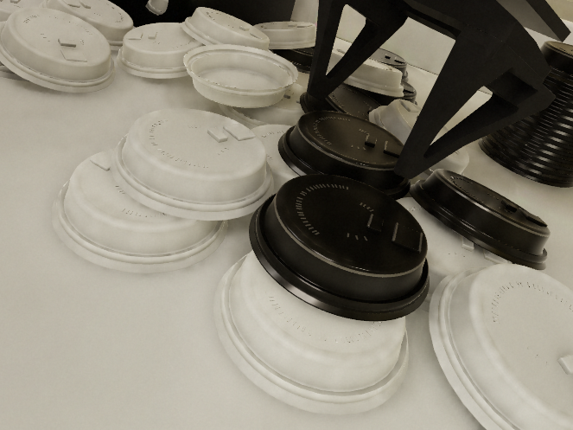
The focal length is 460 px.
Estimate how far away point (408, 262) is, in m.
0.182
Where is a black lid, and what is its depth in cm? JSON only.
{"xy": [357, 239], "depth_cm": 18.9}
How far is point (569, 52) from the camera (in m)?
0.351
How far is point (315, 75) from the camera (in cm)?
29.6
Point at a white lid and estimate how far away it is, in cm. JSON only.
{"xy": [92, 193], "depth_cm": 20.4}
